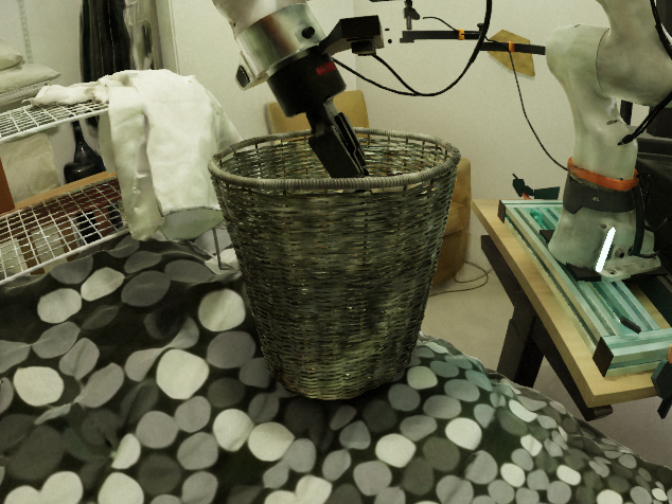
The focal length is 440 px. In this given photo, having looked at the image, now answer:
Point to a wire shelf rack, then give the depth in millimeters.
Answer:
(95,243), 587 millimeters

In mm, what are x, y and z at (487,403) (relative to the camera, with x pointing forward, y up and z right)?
(500, -185, 189)

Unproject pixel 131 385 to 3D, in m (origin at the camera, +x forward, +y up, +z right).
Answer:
(0.534, -0.183, -0.275)

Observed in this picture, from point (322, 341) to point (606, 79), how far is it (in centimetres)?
54.3

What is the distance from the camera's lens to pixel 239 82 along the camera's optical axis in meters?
0.48

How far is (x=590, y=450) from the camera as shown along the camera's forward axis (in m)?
0.45

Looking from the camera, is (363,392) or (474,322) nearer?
(363,392)

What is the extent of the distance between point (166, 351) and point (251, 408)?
16.0 centimetres

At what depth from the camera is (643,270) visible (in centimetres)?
63.6

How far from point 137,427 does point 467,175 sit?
178.3 cm

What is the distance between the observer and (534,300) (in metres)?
0.69

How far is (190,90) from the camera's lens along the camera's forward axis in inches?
23.52

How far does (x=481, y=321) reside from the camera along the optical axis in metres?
1.88

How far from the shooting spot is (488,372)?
65.2 cm

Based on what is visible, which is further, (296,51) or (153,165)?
(153,165)

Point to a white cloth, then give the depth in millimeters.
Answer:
(172, 136), 549 millimeters

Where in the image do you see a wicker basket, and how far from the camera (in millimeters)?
(283,297), 440 millimeters

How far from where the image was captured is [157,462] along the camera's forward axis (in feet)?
1.44

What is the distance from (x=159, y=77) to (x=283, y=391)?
0.49 metres

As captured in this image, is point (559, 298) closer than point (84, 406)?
No
